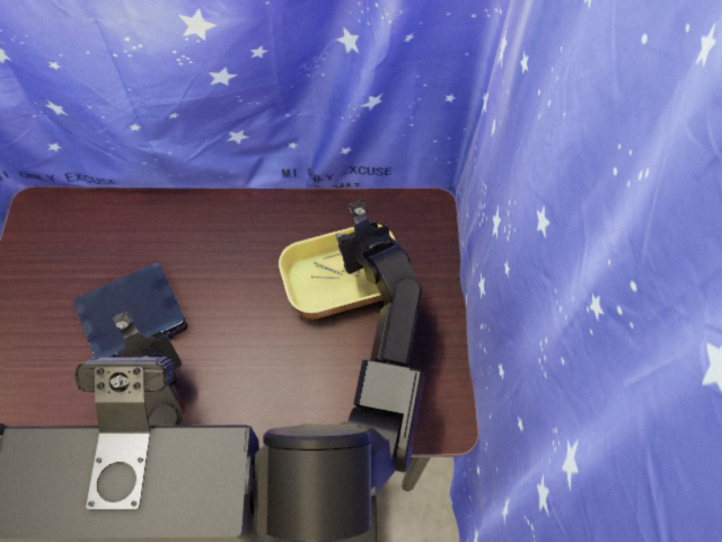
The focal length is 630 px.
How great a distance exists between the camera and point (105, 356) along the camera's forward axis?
1233mm

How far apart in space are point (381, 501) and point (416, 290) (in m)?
0.993

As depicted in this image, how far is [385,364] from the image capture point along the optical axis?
105.5cm

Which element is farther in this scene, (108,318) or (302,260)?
(302,260)

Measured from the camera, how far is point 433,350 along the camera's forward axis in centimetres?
129.1

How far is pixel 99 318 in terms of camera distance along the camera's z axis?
4.165ft

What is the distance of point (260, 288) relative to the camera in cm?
135.0

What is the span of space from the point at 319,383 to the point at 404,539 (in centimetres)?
80.3

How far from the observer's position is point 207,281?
1.355 metres

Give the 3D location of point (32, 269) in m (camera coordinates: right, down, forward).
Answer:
(-0.707, -0.004, 1.363)

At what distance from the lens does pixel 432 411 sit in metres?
1.232

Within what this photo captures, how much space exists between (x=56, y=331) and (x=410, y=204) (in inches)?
31.52

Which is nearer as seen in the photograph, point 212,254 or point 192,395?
point 192,395

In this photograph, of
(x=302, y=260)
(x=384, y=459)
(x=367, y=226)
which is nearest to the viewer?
(x=384, y=459)

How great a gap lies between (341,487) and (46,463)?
0.305 meters

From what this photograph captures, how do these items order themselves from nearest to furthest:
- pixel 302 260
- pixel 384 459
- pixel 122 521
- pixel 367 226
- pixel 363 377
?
pixel 122 521, pixel 384 459, pixel 363 377, pixel 367 226, pixel 302 260

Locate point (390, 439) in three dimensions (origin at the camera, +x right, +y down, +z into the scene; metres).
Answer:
(0.048, 0.269, 1.009)

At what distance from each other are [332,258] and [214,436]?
2.449 feet

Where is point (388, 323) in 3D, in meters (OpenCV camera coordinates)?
(0.047, 0.089, 1.080)

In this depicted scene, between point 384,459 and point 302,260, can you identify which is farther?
point 302,260

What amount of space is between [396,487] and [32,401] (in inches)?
41.65

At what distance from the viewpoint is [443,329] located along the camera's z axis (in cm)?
131.3

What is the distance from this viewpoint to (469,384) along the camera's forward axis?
1.259 meters
